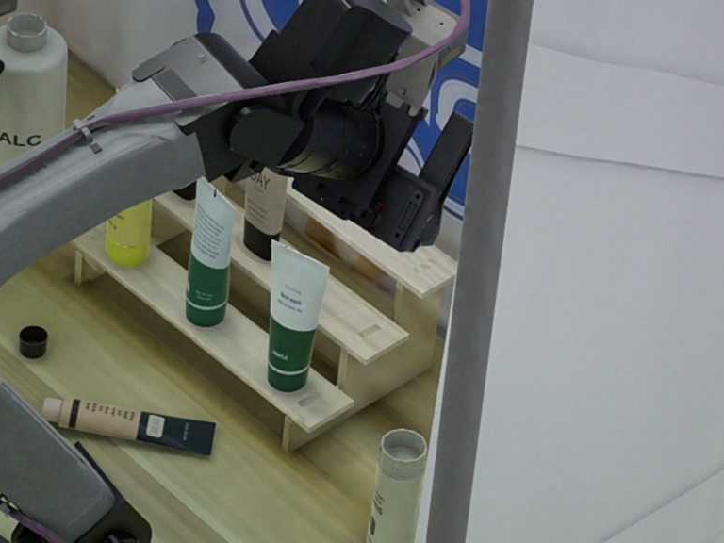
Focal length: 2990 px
Query: Is the distance from the camera to pixel (262, 271) smaller than the distance from the camera to pixel (571, 359)?
Result: no
Query: Is the distance from the camera to pixel (184, 313) smaller than the distance from the camera to pixel (90, 190)?
Result: no
Query: Is the distance from the camera to pixel (573, 67) smaller than the distance from the camera to the white container at (398, 481)?
Result: yes
Query: Guess how far the foundation tube at (122, 425) is from the lens. (Unit: feet) Digits only.
Result: 7.6
Query: Is pixel (139, 427) less than 12 feet away from where the picture was taken?
Result: yes
Query: Guess how far pixel (281, 332) is from the lens. (Unit: feet) Digits only.
Result: 7.5
